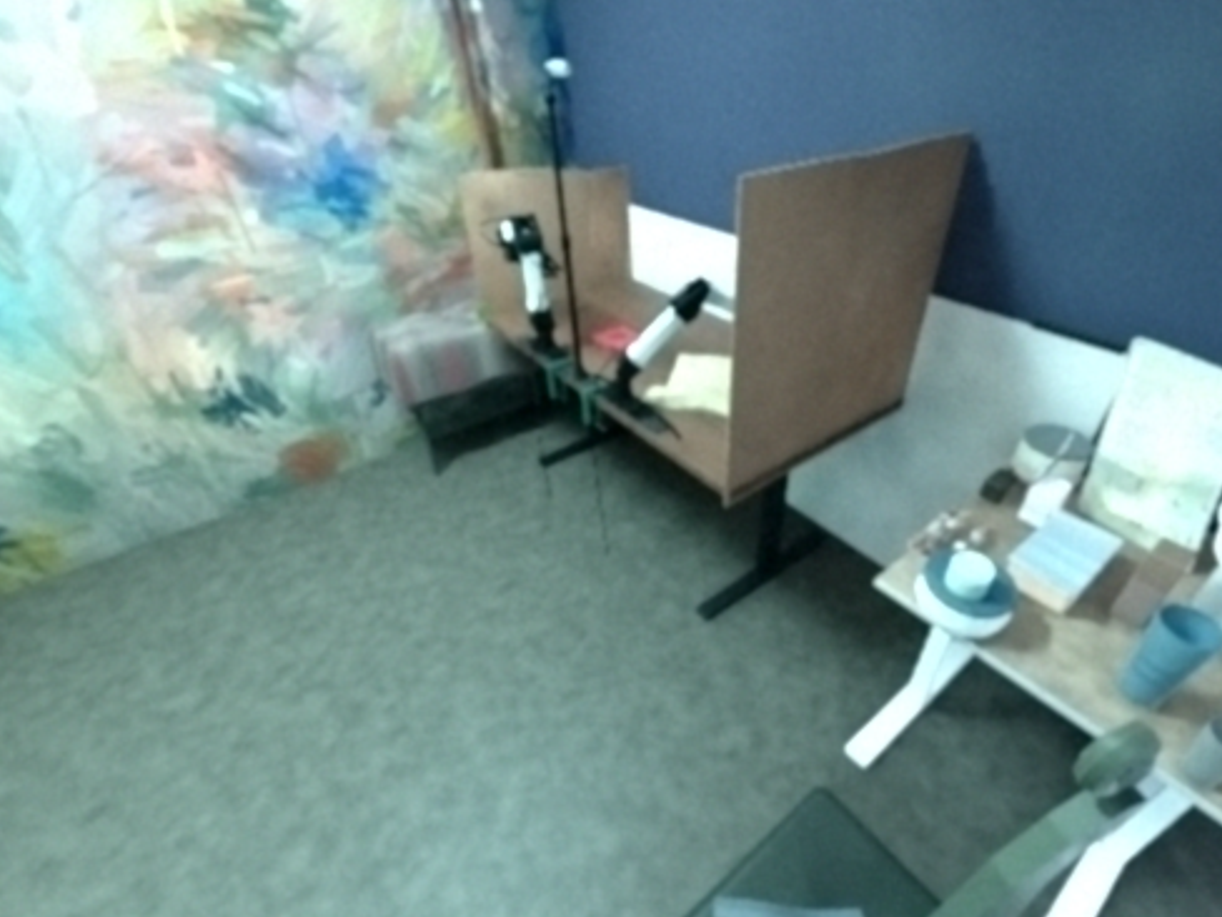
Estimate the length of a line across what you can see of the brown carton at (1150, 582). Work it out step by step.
True size: about 19.4 cm
Edge pixels: (1122, 621), (1180, 544)
Size in pixels = sqrt((1180 - 1122)^2 + (621 - 544)^2) = 96 px
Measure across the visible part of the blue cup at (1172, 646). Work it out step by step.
True size: about 20.0 cm
Edge pixels: (1124, 695), (1205, 614)
Size in pixels = sqrt((1205 - 1124)^2 + (695 - 614)^2) = 115 px
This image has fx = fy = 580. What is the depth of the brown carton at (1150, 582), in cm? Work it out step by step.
Distance from the camera = focal length * true size / size in pixels = 580 * 19.4 / 96 = 117.2 cm
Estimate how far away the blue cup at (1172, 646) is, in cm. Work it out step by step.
Distance from the camera = focal length * true size / size in pixels = 580 * 20.0 / 115 = 100.9 cm
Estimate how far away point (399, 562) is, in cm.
240.7
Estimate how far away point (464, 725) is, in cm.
183.7
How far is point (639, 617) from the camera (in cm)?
216.6
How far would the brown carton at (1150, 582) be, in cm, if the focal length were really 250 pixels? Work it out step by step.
Distance from the camera = focal length * true size / size in pixels = 250 * 19.4 / 96 = 50.5 cm
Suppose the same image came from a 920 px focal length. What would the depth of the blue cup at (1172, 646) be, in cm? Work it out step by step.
Distance from the camera = focal length * true size / size in pixels = 920 * 20.0 / 115 = 160.0 cm
